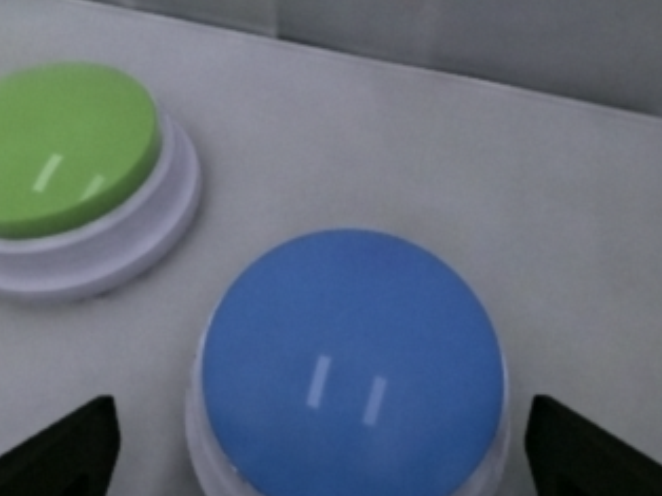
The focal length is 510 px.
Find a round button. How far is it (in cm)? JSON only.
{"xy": [283, 406], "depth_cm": 10.5}
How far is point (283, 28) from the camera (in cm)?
24.9
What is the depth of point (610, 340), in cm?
15.8
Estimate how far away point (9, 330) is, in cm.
15.7
